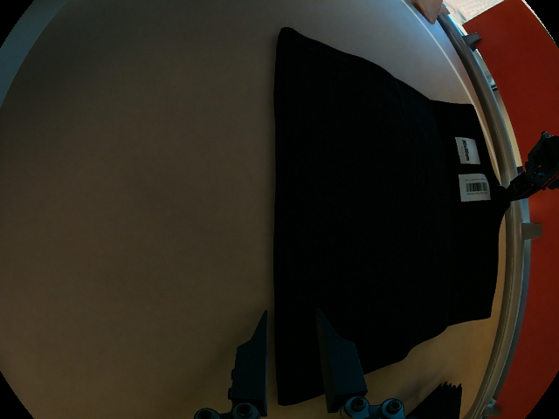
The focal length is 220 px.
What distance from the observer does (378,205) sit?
0.17 metres

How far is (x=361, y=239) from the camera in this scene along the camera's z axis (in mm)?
156

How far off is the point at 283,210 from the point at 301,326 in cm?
7.7

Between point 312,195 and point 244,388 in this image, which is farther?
point 312,195

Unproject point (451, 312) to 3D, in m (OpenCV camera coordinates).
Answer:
(0.220, 0.131, 0.203)

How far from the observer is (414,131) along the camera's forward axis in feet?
0.68

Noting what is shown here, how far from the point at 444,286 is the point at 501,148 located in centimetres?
55.9

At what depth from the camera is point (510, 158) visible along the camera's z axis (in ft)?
1.25

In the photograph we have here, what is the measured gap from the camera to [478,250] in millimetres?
202

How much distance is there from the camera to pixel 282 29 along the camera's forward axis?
0.15 m

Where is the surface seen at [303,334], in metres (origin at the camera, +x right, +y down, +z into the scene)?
(0.016, 0.083, 0.131)

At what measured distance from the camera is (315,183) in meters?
0.15

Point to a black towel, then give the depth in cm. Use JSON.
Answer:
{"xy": [421, 209], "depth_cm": 19.2}

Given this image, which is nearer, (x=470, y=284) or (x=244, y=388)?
(x=244, y=388)

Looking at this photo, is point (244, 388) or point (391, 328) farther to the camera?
point (391, 328)

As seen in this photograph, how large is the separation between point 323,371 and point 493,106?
81.6 centimetres

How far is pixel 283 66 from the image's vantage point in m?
0.15

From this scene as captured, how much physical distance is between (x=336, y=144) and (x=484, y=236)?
24.1 cm
